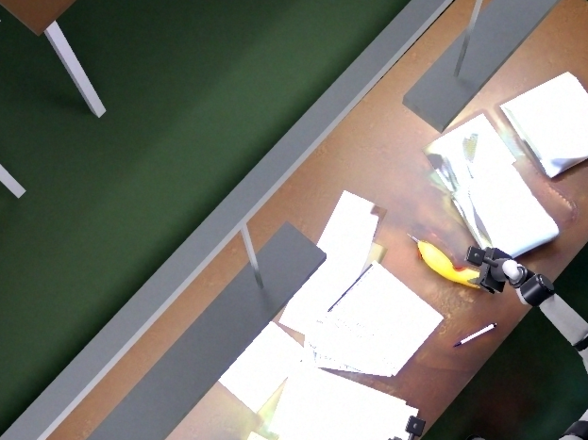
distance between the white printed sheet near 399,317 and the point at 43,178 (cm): 168
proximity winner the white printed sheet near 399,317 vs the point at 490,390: white printed sheet near 399,317
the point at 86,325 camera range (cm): 337
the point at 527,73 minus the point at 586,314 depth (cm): -63
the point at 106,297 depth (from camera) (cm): 340
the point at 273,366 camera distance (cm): 248
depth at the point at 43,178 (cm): 354
